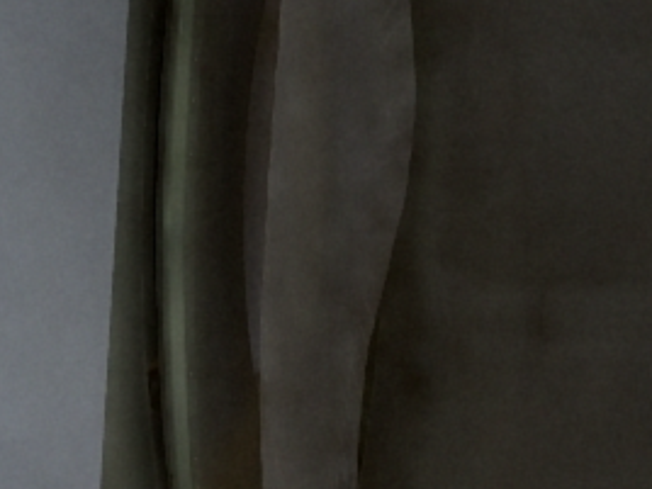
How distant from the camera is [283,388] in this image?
0.428 m

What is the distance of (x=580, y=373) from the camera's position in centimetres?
58.9

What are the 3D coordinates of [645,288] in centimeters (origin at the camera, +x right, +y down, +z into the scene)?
(11.6, 1.6, 58.8)

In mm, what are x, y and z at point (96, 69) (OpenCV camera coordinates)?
(-42, -32, 300)

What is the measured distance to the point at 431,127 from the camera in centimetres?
60.3

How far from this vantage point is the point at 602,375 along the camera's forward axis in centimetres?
58.8

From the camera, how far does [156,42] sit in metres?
0.347

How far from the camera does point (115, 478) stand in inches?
11.88

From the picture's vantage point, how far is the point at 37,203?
0.985 feet

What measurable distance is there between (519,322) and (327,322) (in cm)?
13.3

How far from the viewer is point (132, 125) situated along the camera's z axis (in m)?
0.304

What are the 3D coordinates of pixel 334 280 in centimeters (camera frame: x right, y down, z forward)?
(0.3, 1.1, 48.8)

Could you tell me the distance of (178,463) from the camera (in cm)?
31.3
